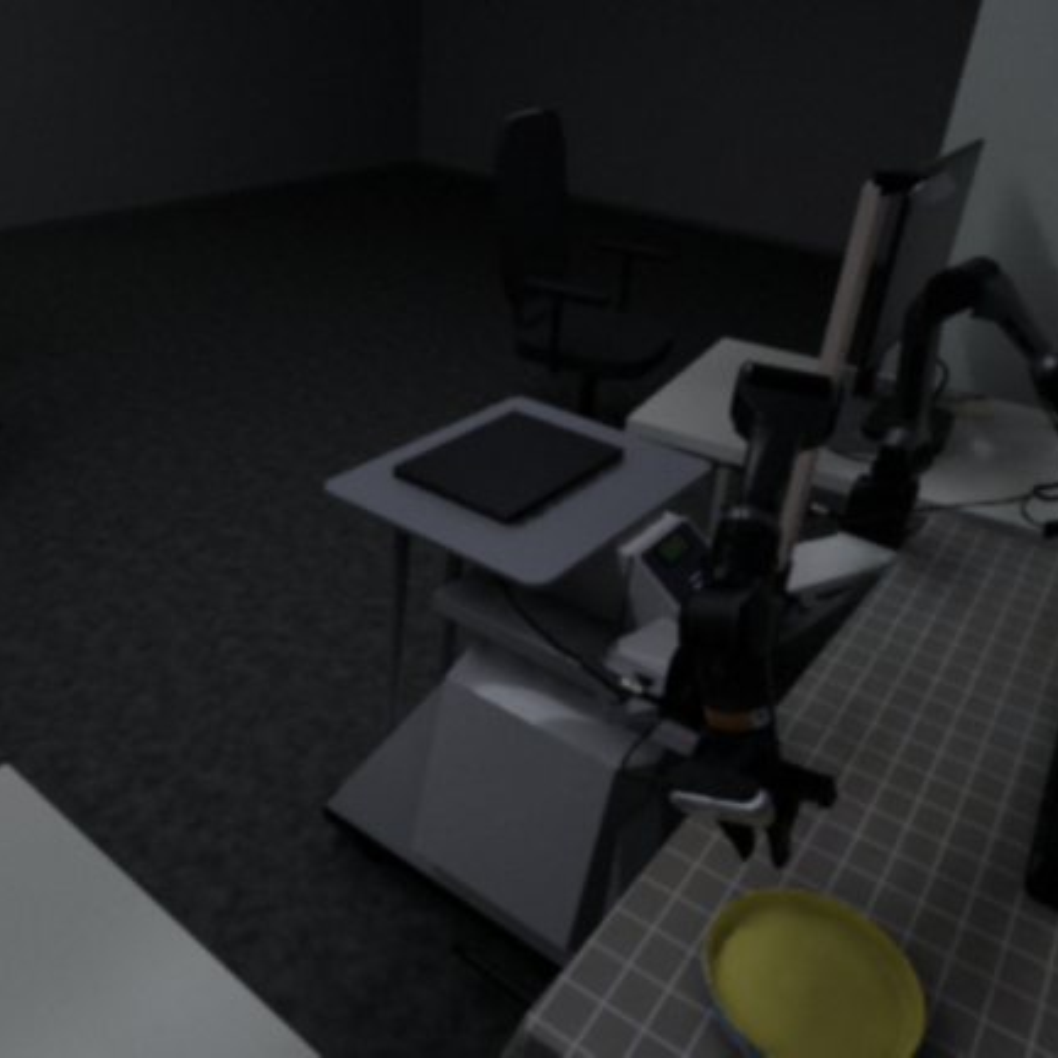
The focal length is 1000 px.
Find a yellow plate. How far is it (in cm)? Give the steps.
Position in the image: (848, 975)
Edge pixels: (705, 973), (915, 973)
Apparent size = 915 - 705 = 210 px
Physical size: about 18.2 cm
Distance = focal length * physical size / apparent size = 1000 * 18.2 / 210 = 86.7 cm
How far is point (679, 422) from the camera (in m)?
1.959
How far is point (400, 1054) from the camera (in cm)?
157.1
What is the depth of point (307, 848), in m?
1.914
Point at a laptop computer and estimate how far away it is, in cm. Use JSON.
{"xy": [488, 468], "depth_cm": 156.0}
